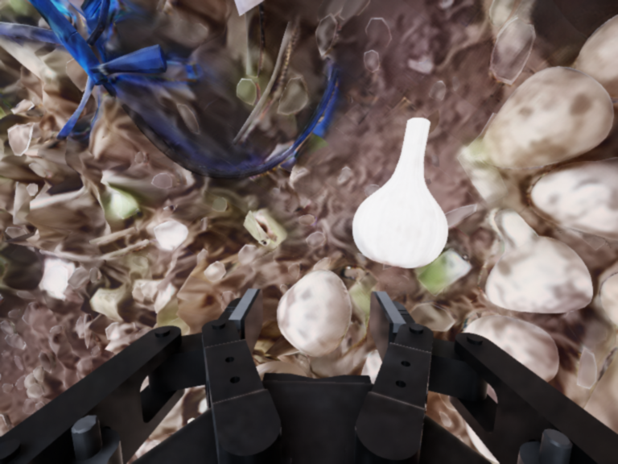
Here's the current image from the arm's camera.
How far off is the garlic bulb located at (x=313, y=306) from whoever took this picture? Reply in plain English. -> That's 14.1 centimetres.
Distance of the point at (x=523, y=31) from the lens? Reply in plain English. -> It's about 15.0 centimetres away.
What's the depth of the point at (x=83, y=306) in this frame? Reply in plain English. -> I'd estimate 19.2 centimetres.
What's the camera-distance offset of the point at (x=183, y=423) beyond the point at (x=587, y=249)? Reply in plain English. -> Just about 5.1 centimetres.
Depth estimate for the point at (x=278, y=18), please. Reply in plain English. -> 16.3 centimetres.
Work out which of the point at (x=593, y=109) and the point at (x=451, y=461) is closer to the camera. Reply in plain English. -> The point at (x=451, y=461) is closest.
Between the garlic bulb located at (x=313, y=306) and the point at (x=593, y=109), what's the distance? Reply in plain English. -> Roughly 14.6 centimetres.
